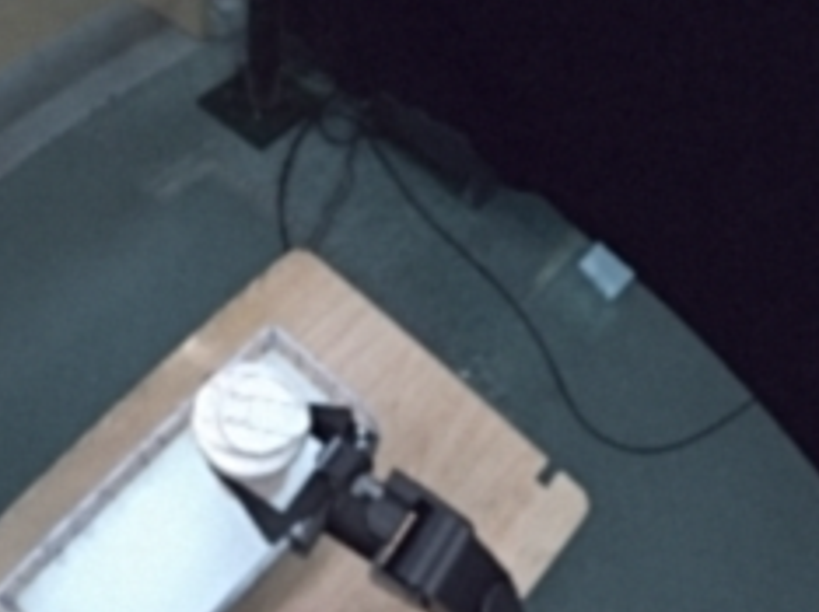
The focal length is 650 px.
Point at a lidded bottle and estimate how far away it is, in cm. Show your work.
Position in the image: (267, 435)
Edges: (196, 396), (304, 450)
Apparent size = √((304 − 196)² + (450 − 396)²) = 121 px
Physical size ≈ 8.4 cm
Distance from the camera = focal length × physical size / apparent size = 650 × 8.4 / 121 = 45.1 cm
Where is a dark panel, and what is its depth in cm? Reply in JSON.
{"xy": [393, 131], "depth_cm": 180.5}
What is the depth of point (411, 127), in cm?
180.5
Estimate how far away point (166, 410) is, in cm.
88.2
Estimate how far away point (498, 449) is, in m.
0.920
